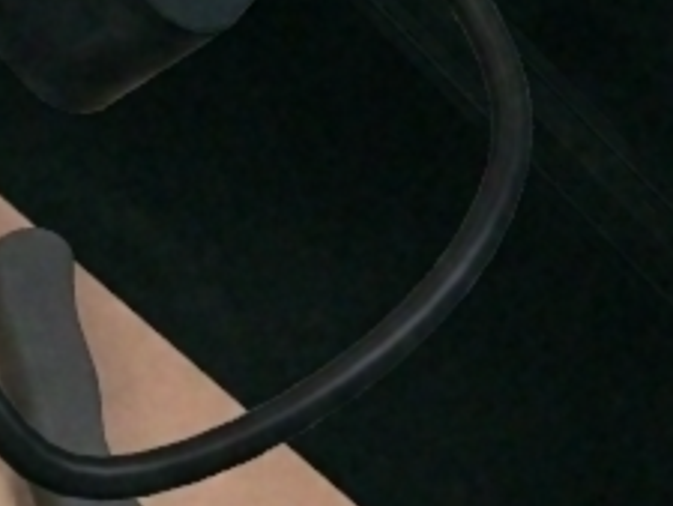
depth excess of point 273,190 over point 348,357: 371 millimeters
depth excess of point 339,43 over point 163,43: 410 millimeters
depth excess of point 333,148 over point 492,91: 361 millimeters
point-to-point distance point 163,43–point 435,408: 382 millimeters
